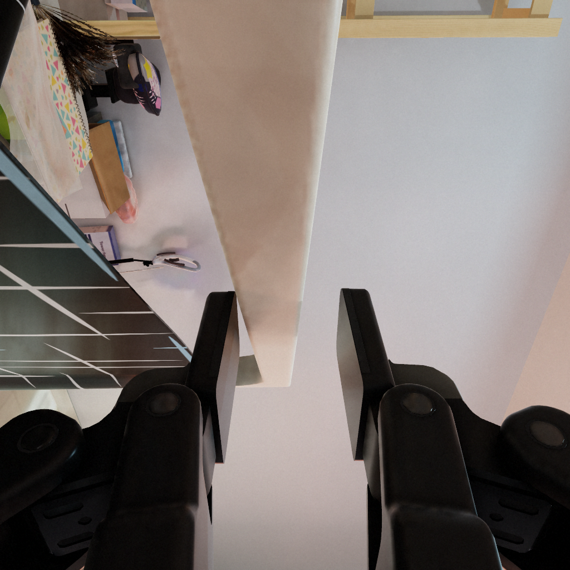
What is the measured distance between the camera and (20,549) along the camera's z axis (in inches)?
2.89

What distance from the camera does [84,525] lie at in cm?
7.0

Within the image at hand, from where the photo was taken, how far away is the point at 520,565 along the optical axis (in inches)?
2.80

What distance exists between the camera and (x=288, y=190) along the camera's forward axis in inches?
1.98

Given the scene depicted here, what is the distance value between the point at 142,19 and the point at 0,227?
5.470ft

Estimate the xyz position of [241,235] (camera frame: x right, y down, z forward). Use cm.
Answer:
(-0.6, -0.7, 6.1)

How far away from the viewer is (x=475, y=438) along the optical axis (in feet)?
0.24

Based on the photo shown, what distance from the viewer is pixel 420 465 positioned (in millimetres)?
61

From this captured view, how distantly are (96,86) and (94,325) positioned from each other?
1664 mm

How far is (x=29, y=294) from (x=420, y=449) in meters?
0.09

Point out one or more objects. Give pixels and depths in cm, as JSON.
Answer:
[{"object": "brown cardboard box", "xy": [105, 162], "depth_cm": 144.7}, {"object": "feather duster", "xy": [75, 45], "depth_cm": 97.8}]

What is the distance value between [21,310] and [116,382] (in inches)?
4.33

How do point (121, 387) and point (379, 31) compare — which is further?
point (379, 31)

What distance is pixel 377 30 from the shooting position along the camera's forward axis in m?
1.18

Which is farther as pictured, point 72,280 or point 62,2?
point 62,2

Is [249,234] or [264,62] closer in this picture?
[264,62]

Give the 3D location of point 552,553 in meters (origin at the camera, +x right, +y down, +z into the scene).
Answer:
(0.045, 0.045, 0.073)

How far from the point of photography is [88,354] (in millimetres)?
166
